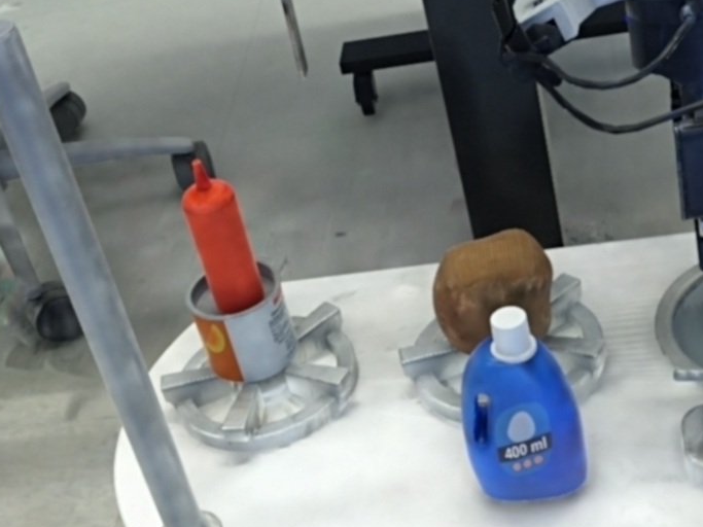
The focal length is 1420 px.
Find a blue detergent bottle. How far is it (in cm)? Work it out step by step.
Position in the image: (523, 400)
Endpoints: (462, 426), (579, 407)
Size in pixels = √((579 − 462)² + (426 − 407)²) = 119 px
Actual size ≈ 6.9 cm
Depth = focal length × actual size ÷ size in pixels = 1420 × 6.9 ÷ 119 = 82.3 cm
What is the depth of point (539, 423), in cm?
81.3
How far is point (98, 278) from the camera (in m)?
0.756
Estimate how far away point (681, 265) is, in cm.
100.5
